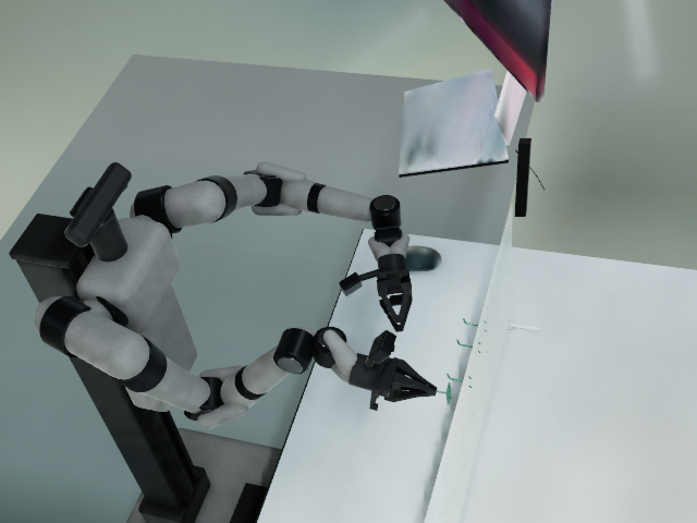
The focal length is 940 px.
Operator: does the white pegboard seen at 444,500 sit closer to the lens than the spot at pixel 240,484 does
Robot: yep
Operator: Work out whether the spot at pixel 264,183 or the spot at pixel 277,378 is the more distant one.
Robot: the spot at pixel 264,183
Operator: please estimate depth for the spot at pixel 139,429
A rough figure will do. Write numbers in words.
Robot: two hundred thirteen centimetres
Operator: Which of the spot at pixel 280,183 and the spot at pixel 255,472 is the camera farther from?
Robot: the spot at pixel 255,472
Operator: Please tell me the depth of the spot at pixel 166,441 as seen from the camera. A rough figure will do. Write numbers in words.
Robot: two hundred twenty-four centimetres
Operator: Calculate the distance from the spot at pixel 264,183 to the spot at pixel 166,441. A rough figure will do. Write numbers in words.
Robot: sixty-eight centimetres
